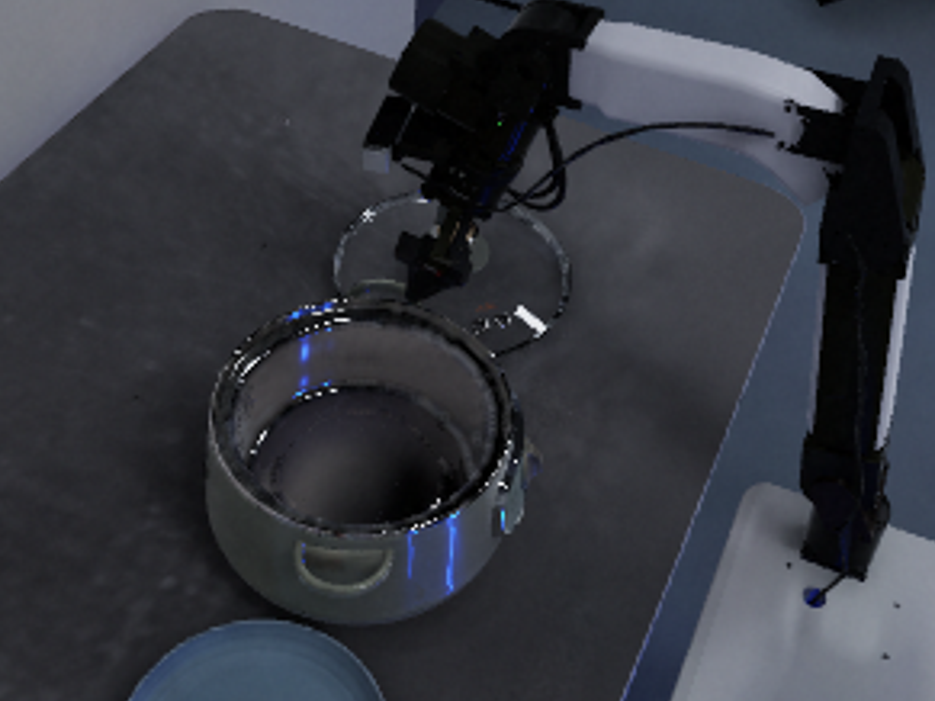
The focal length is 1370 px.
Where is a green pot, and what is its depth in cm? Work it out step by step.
Pixel: (425, 442)
Endpoints: (288, 312), (436, 607)
Size in the image = √((436 - 288)² + (607 - 312)²) = 330 px
True size ≈ 26.7 cm
Depth = focal length × true size / size in the image = 1370 × 26.7 / 330 = 110.8 cm
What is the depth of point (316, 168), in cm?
148.0
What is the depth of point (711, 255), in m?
1.426
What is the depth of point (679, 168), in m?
1.527
